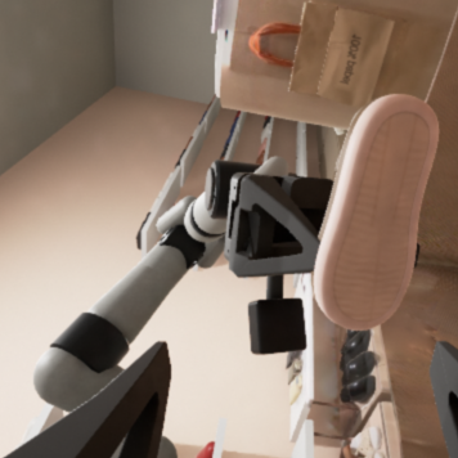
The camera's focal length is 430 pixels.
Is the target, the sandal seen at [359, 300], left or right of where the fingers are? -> right
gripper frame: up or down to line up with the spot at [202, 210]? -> down
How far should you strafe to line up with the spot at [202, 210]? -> left: 10.1 centimetres
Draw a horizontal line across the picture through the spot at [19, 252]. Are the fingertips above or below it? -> below
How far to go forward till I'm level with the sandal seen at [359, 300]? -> 9.2 centimetres
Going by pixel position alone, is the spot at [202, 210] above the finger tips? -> yes
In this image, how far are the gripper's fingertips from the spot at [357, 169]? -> 10.3 centimetres
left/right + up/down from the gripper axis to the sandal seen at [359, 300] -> right: 3.9 centimetres / down: 5.1 centimetres
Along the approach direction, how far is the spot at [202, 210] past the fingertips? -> 37.7 centimetres
